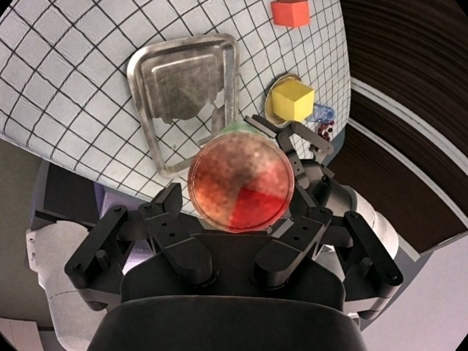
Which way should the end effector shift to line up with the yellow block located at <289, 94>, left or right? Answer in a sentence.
From the hand's current position, the yellow block located at <289, 94> is to the right.

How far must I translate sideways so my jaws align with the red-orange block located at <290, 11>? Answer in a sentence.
Compared with the fingertips, the red-orange block located at <290, 11> sits off to the side by 9.1 cm right.

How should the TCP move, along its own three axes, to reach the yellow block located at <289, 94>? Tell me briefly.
You'd move 10.9 cm right, 9.9 cm up and 27.8 cm forward.

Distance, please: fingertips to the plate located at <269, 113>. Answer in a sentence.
Measured at the fingertips, my distance to the plate located at <269, 113> is 35.0 cm.

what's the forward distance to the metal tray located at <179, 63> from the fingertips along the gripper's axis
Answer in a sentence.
In the gripper's forward direction, the gap from the tips to the metal tray located at <179, 63> measures 15.3 cm.

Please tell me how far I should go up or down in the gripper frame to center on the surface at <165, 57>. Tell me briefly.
Shift 14.7 cm up.

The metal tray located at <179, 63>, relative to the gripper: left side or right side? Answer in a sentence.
To center on the metal tray located at <179, 63>, the arm must translate left.

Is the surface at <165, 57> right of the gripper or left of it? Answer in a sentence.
To bring the tool in line with the surface at <165, 57>, nudge it left.

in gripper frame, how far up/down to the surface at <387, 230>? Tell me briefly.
You'd move 8.7 cm down.

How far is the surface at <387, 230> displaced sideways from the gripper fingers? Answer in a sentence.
Taken left-right from the claw, the surface at <387, 230> is located 22.8 cm right.

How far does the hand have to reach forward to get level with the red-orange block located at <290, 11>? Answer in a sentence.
Measured along the approach axis, the fingertips are short of the red-orange block located at <290, 11> by 18.1 cm.

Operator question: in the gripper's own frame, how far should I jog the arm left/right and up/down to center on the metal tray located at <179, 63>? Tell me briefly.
It's 8.8 cm left and 14.0 cm up.

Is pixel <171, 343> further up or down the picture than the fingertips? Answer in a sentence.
Pixel <171, 343> is further down in the picture.

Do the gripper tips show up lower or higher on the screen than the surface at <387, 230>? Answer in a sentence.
The gripper tips are higher in the shot.

